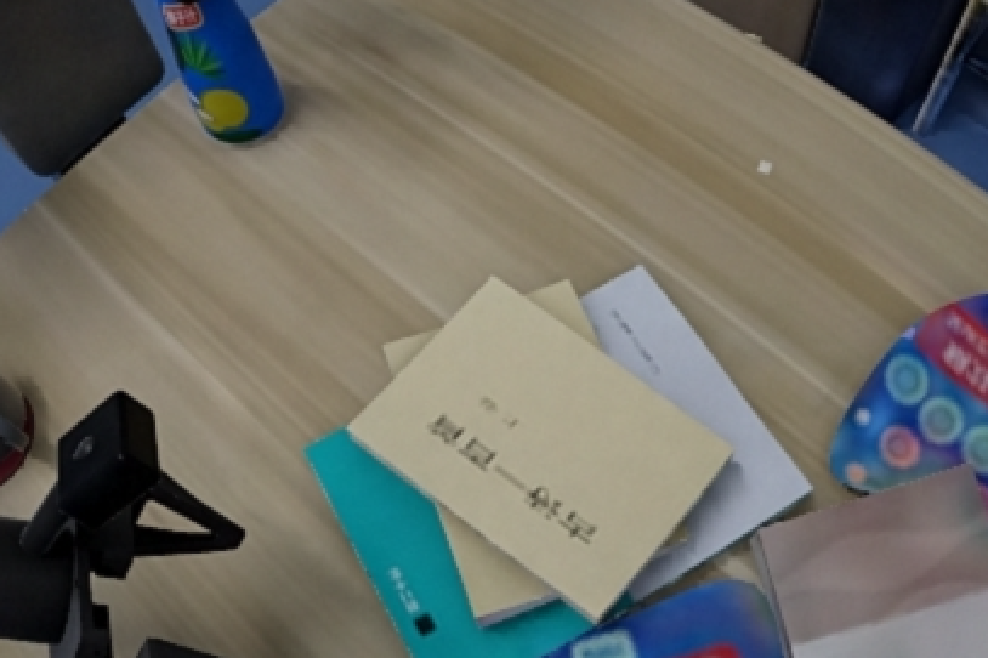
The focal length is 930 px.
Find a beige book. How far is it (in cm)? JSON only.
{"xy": [549, 404], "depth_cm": 56.1}
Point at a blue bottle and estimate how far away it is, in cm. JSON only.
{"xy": [231, 93], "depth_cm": 68.7}
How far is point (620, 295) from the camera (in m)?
0.632
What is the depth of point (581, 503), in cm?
53.3
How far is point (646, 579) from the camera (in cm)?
55.5
